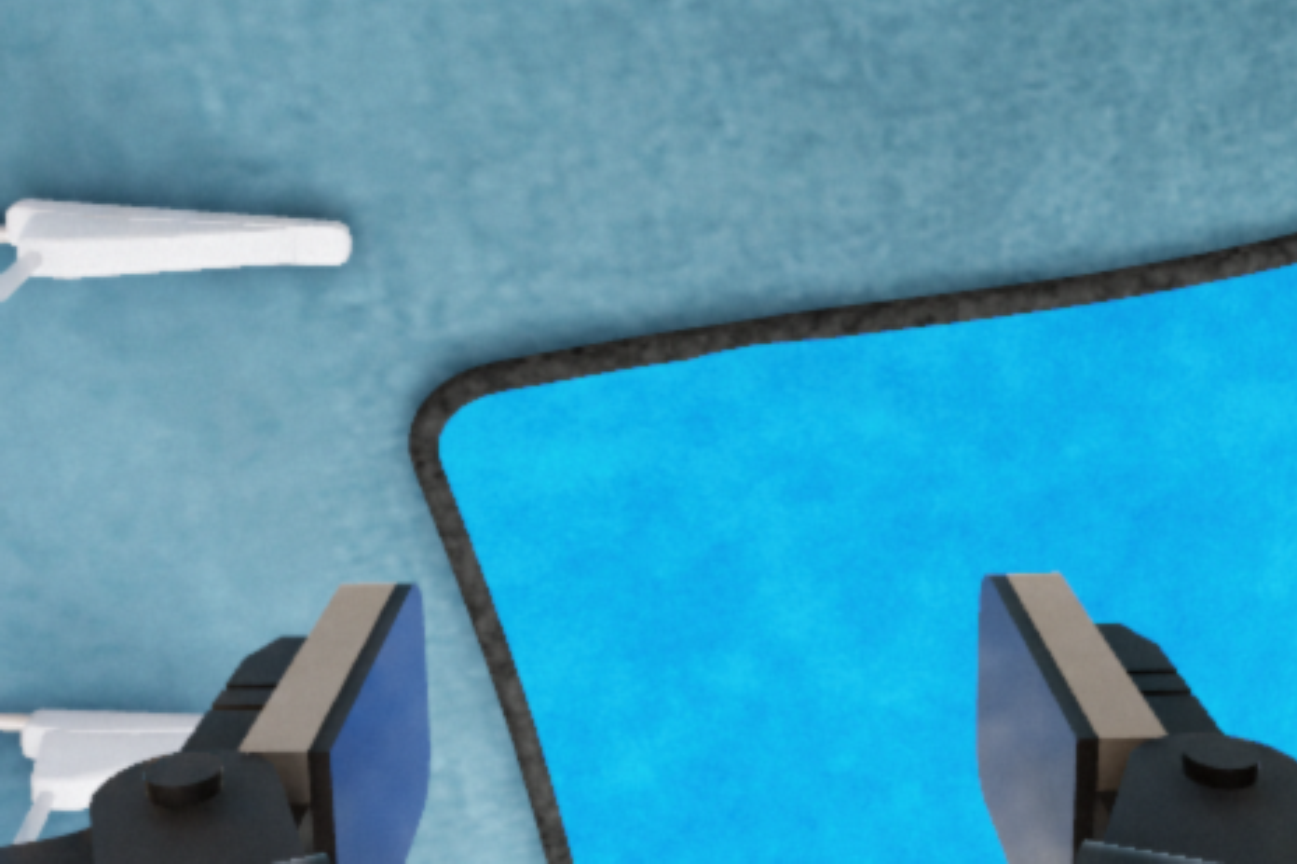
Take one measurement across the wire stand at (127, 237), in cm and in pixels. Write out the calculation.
Physical size ~ 7.0 cm
Edge pixels: (17, 249), (313, 218)
Apparent size = sqrt((313 - 17)**2 + (249 - 218)**2) = 298 px
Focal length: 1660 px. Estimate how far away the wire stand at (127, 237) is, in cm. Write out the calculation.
Distance from the camera = focal length * physical size / apparent size = 1660 * 7.0 / 298 = 39.0 cm
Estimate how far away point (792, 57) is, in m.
0.42
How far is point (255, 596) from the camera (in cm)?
45.0
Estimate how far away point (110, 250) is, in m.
0.39
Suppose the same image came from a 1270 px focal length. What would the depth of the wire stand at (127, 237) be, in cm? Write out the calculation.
Distance from the camera = focal length * physical size / apparent size = 1270 * 7.0 / 298 = 29.8 cm
